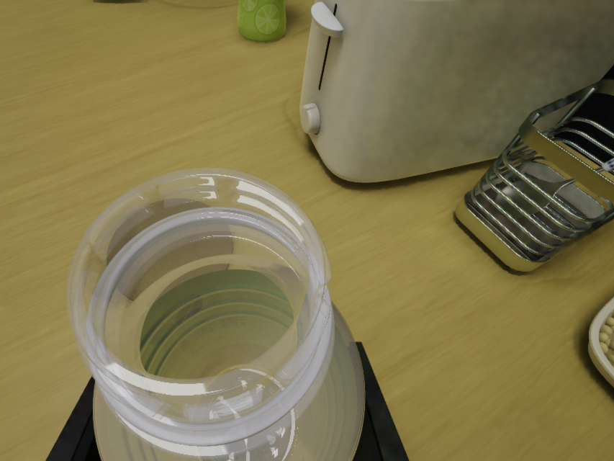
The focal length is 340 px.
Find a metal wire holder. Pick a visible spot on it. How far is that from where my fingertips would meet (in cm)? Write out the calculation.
Where the fingertips would meet: pixel (236, 366), depth ≈ 12.4 cm
Metal wire holder: pixel (494, 229), depth ≈ 28.2 cm
Ahead = object depth − fingertip depth = 28.2 − 12.4 = 15.8 cm
Right of the fingertips ≈ 20.3 cm
Down from the fingertips ≈ -5.0 cm
Distance = √(ahead² + right² + down²) = √(15.8² + 20.3² + (-5.0)²) = 26.2 cm
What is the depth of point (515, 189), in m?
0.236
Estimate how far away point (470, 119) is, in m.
0.262
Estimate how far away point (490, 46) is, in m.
0.211
